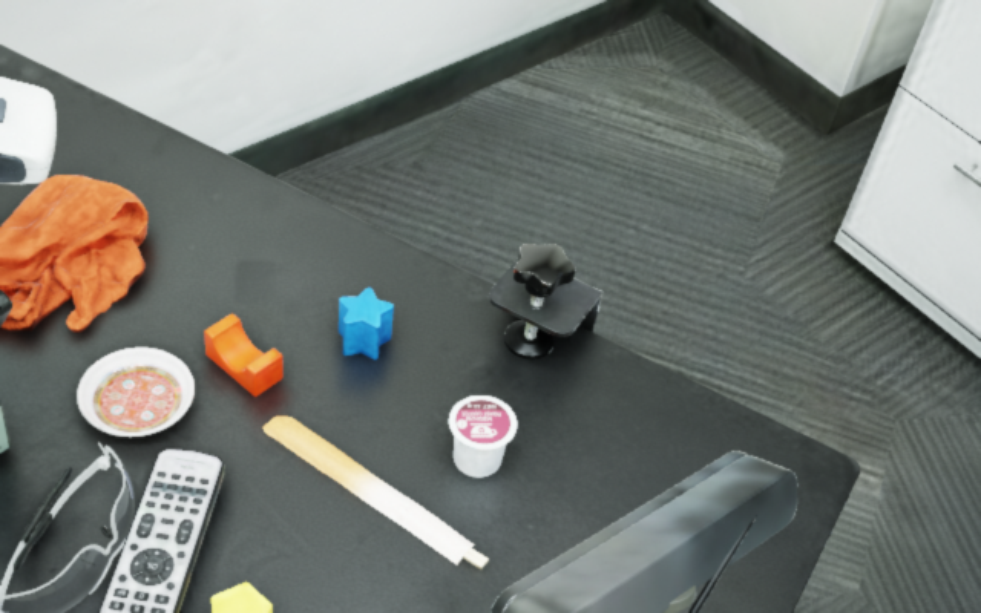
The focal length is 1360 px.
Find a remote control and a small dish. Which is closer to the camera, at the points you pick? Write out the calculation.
Remote control: at (157, 575), depth ~ 91.8 cm
Small dish: at (146, 391), depth ~ 104.6 cm
Depths: 91.8 < 104.6
Closer to the camera: remote control
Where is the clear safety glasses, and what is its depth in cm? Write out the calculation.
Position in the image: (123, 512)
Edge pixels: (32, 516), (111, 563)
Size in the image = sqrt((111 - 32)**2 + (563 - 516)**2) = 92 px
Actual size ~ 6.6 cm
Depth = focal length * actual size / size in the image = 1360 * 6.6 / 92 = 97.6 cm
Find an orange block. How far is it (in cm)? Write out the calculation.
Position in the image: (221, 340)
Edge pixels: (211, 326), (276, 382)
Size in the image = sqrt((276 - 211)**2 + (382 - 326)**2) = 86 px
Actual size ~ 6.8 cm
Depth = focal length * actual size / size in the image = 1360 * 6.8 / 86 = 107.5 cm
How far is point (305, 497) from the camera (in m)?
1.00
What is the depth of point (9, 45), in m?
1.90
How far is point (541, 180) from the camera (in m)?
2.52
